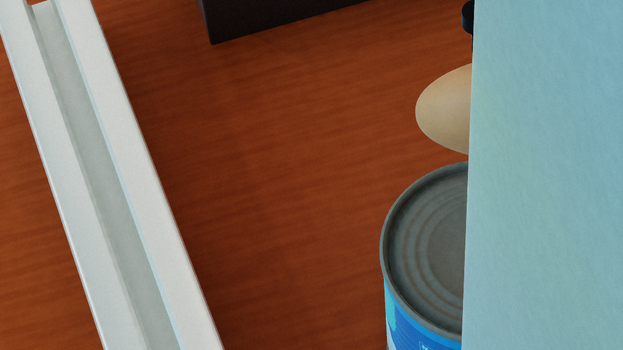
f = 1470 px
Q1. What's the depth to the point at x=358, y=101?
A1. The camera is 59.2 cm from the point at x=358, y=101.

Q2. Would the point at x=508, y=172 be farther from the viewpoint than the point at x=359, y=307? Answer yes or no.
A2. no

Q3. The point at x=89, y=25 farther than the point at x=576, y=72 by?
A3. I'd say 38.4 cm.

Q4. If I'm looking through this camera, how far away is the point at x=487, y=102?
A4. Maybe 23.6 cm.

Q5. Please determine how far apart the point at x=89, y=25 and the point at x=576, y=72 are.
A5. Around 40.5 cm, point to point.

